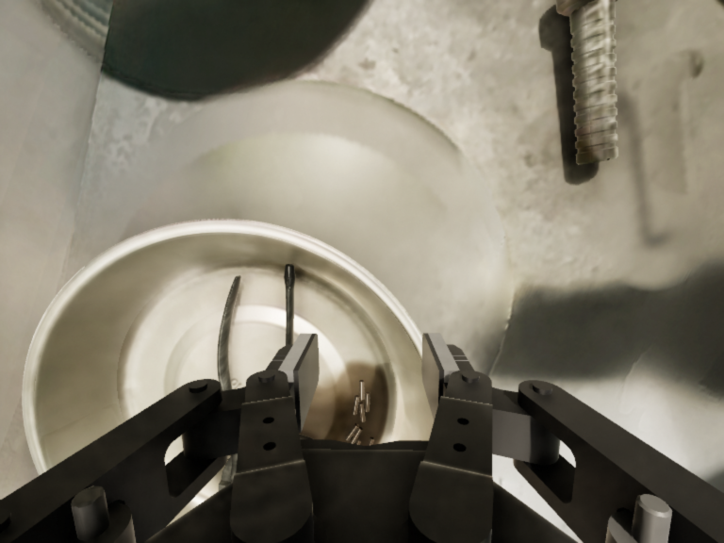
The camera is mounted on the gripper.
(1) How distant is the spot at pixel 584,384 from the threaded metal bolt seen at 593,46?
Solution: Looks like 19.8 cm.
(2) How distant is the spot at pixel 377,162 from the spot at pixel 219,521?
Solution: Looks like 19.5 cm.
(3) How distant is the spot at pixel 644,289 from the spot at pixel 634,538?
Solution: Looks like 21.1 cm.
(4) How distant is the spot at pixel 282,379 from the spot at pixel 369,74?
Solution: Looks like 18.1 cm.
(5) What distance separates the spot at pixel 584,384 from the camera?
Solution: Looks like 24.1 cm.
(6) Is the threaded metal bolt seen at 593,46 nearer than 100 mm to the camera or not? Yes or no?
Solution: no
